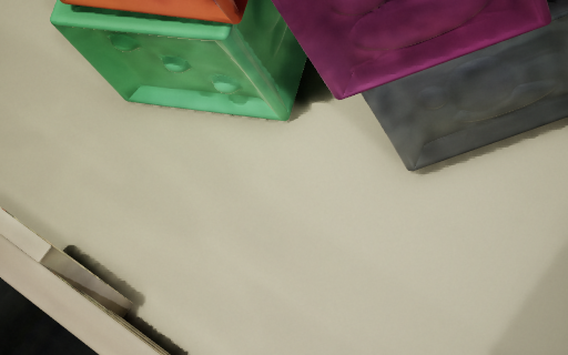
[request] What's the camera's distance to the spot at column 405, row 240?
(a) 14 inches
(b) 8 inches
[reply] (a)
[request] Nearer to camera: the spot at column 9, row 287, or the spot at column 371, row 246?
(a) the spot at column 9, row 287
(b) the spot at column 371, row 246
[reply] (b)
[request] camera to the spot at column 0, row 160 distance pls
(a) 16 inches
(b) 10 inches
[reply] (a)
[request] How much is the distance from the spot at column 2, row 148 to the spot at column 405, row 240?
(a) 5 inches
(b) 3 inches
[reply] (a)
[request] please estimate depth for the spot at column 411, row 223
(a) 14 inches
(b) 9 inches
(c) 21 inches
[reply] (a)
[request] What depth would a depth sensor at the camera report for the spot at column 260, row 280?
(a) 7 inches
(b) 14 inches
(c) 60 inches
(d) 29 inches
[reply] (b)
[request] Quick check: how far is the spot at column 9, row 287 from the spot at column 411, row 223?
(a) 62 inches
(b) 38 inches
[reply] (b)
